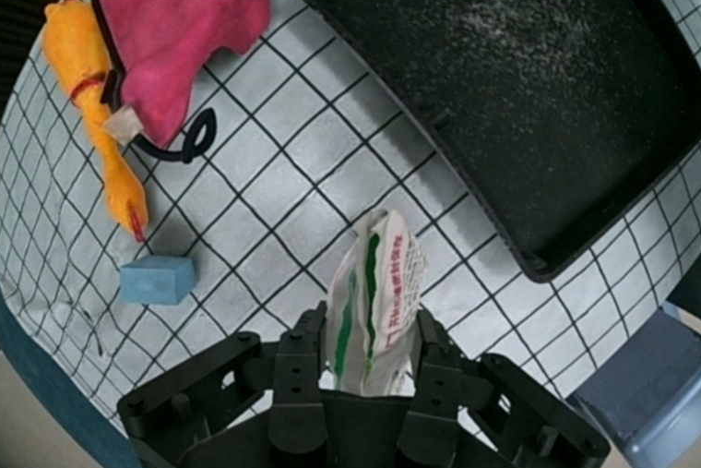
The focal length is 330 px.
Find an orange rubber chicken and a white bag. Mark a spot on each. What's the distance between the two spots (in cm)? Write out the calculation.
Orange rubber chicken: at (85, 83), depth ≈ 16.1 cm
White bag: at (388, 306), depth ≈ 10.1 cm
Offset in the image plane ≈ 29.8 cm
Depth offset = 16.1 - 10.1 = 6.0 cm
Total distance = √(offset in the image plane² + depth offset²) = √(29.8² + 6.0²) = 30.4 cm
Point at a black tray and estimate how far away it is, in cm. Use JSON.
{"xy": [471, 36], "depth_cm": 19.1}
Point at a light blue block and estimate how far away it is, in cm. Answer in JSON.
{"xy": [165, 286], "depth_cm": 19.6}
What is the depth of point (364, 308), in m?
0.096
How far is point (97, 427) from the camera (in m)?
0.317
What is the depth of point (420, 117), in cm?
18.2
